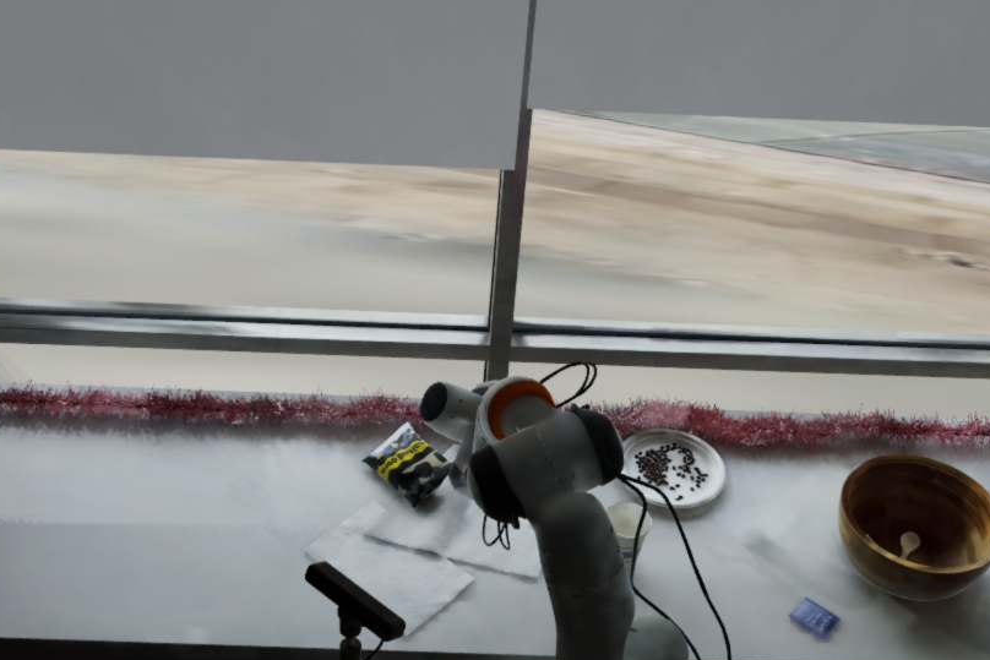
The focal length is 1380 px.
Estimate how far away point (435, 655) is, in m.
2.426
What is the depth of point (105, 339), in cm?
294.9
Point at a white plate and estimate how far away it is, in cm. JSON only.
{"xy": [642, 442], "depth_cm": 282.4}
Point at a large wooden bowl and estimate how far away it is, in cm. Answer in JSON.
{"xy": [950, 534], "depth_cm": 263.6}
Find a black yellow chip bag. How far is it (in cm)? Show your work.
Position in the image: (414, 462)
Endpoints: (390, 484), (428, 444)
Apparent size = √((428 − 390)² + (484 − 444)²) = 55 px
Actual size ≈ 10.7 cm
Distance = focal length × actual size ÷ apparent size = 1380 × 10.7 ÷ 55 = 268.5 cm
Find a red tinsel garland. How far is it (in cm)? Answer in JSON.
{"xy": [770, 425], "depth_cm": 284.8}
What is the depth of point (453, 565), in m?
2.568
